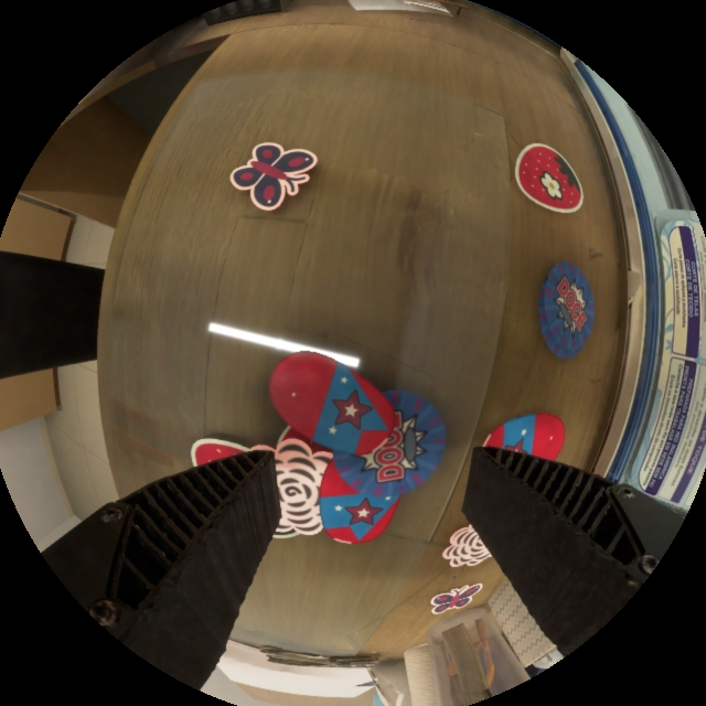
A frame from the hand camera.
What depth would a depth sensor at the camera report for point (398, 439)?
Answer: 10.3 cm
Point (327, 407) further away than point (438, 597)? (Y/N)
Answer: N
How much distance separates the camera from point (483, 578)?
Answer: 13.0 cm
Tell me if point (365, 423) is farther away than point (126, 182). (Y/N)
Answer: N
